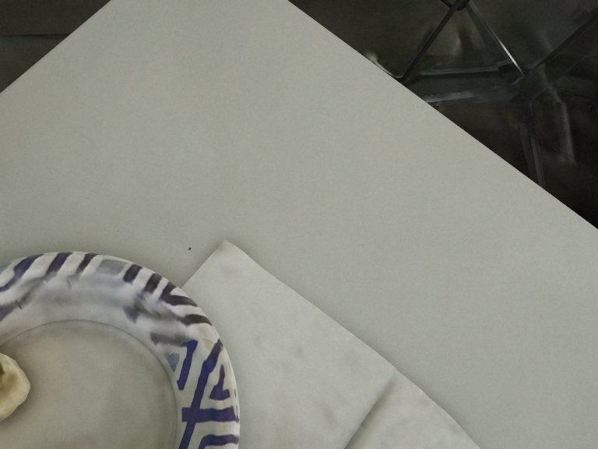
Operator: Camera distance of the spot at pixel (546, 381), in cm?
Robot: 36.2 cm
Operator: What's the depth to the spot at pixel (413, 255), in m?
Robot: 0.365 m
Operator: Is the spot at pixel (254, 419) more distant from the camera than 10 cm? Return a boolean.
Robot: true
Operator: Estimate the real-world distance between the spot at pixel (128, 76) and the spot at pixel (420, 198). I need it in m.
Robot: 0.206 m
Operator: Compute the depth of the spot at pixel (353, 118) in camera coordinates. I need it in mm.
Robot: 390 mm
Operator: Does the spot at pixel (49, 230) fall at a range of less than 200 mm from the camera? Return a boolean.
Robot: false
